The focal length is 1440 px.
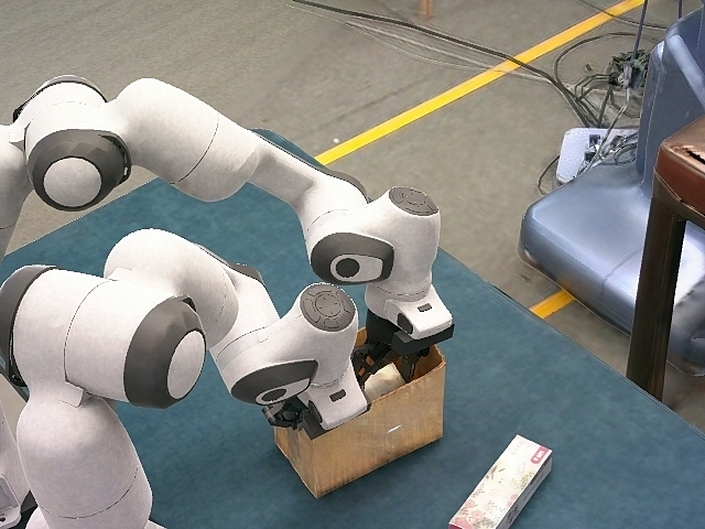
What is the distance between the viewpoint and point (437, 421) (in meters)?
2.144

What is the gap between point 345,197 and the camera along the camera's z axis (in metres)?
1.957

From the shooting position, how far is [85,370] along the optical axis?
135.5cm

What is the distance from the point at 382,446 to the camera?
82.87 inches

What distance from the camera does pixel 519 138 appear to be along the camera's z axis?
394.7 centimetres

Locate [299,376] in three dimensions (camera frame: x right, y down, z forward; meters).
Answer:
(-0.065, 0.135, 1.740)

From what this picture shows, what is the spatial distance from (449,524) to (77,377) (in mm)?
790

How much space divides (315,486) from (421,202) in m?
0.454

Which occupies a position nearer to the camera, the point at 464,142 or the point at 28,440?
the point at 28,440

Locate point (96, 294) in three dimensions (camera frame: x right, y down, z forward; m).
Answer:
(-0.243, 0.029, 1.368)

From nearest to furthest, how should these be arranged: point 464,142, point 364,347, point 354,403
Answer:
point 354,403 → point 364,347 → point 464,142

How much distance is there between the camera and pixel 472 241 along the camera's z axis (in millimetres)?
3634

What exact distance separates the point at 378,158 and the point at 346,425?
1.953 meters

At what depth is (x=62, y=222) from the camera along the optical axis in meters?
3.750

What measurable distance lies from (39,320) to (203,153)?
0.463 m

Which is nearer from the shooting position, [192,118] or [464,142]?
[192,118]

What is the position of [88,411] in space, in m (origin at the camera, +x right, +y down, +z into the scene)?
(-0.251, 0.140, 1.372)

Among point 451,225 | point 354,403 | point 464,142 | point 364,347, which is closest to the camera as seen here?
point 354,403

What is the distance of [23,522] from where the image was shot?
6.923 feet

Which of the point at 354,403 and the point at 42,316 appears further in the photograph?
the point at 354,403

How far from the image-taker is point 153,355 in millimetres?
1330

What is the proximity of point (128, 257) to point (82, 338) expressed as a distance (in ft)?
0.403

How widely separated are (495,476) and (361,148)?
1.992 m
